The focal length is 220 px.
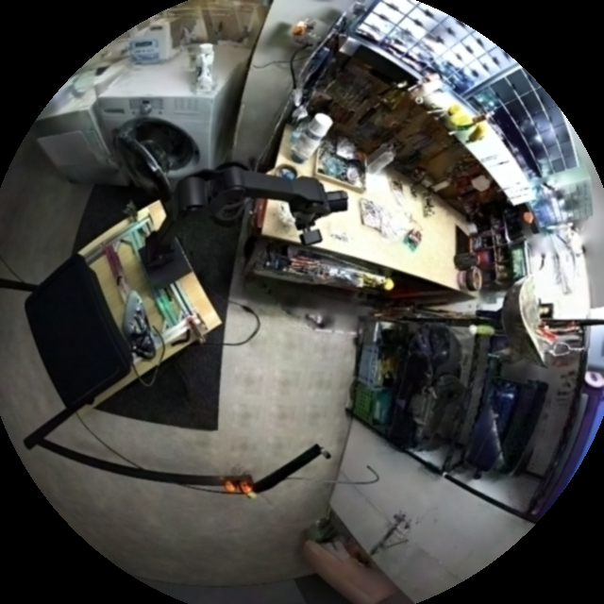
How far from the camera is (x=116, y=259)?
650 mm

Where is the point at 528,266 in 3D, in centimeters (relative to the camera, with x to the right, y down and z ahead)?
(132.5, -20.7, 80.8)

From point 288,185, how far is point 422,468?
161.3cm

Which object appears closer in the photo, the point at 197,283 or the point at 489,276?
the point at 197,283

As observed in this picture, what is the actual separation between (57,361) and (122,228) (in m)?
0.581

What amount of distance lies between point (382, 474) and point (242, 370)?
4.489 ft

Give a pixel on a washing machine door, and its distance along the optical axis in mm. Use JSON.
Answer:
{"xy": [146, 153], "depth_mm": 676}

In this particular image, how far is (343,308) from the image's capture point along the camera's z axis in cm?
190.1

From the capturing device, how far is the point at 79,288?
0.483m

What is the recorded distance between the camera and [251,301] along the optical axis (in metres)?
1.624

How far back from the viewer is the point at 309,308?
1.787 metres

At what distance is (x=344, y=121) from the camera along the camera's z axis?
2.395 feet

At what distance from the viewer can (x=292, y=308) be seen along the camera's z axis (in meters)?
1.736

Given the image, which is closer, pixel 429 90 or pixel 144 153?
pixel 429 90

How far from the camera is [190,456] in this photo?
136.0 centimetres

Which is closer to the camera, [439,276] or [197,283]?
[197,283]

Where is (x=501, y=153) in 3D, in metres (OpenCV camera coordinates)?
(0.701, -0.522, 0.424)

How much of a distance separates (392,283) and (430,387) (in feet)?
2.136
